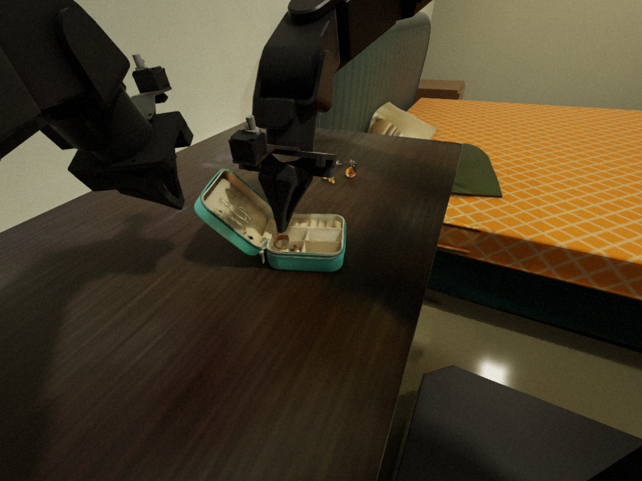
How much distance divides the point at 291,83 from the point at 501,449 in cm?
81.6

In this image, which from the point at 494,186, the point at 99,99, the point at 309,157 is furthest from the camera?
the point at 494,186

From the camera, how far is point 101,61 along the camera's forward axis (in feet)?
0.709

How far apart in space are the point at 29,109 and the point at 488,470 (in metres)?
0.876

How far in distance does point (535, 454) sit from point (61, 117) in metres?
0.953

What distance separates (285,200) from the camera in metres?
0.354

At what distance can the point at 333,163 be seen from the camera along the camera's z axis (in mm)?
368

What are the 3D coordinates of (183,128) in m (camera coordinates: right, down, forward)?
(-0.134, -0.107, 0.291)

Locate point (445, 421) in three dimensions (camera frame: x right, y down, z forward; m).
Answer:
(0.282, 0.420, 0.710)

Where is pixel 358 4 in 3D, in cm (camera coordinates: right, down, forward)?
(3.8, -25.6, 35.1)

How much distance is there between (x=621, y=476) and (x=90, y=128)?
2.490ft

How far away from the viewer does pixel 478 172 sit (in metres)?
1.271

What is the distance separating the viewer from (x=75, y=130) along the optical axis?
0.227m

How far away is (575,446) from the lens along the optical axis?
67.7cm

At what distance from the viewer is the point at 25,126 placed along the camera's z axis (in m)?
0.157

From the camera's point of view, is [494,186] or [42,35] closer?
[42,35]

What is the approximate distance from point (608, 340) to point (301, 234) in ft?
4.463

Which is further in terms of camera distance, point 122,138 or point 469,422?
point 469,422

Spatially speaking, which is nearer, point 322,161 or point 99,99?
point 99,99

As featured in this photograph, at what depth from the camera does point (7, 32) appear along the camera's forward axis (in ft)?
0.534

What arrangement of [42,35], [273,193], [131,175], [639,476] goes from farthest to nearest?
[639,476] → [273,193] → [131,175] → [42,35]

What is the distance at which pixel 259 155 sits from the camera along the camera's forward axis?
0.282 m

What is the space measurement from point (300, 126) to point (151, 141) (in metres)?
0.148
